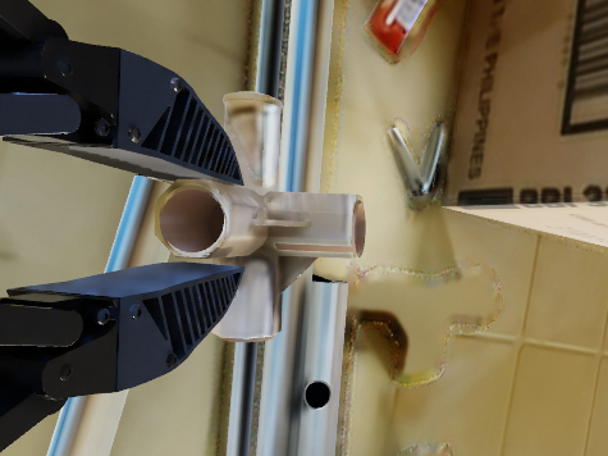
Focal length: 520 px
**Question:** Would the spot at (579, 228) be more than 0.2 m from the camera in this shot? Return a boolean.
**Answer:** true

**Question:** How far from the camera would you say the spot at (284, 255) is?
**Answer:** roughly 0.213 m

**Question:** Quick one: depth of the pipe connector at pixel (274, 231)?
**Answer:** roughly 0.206 m

**Question:** does the camera sit more than 0.4 m from the spot at (600, 229)
Return a boolean.
**Answer:** false

**Question:** Can you measure the spot at (318, 95) to the pipe connector at pixel (274, 231)?
**Answer:** roughly 0.083 m

**Question:** The spot at (272, 297) and the spot at (510, 50): distance?
**Answer:** roughly 0.189 m

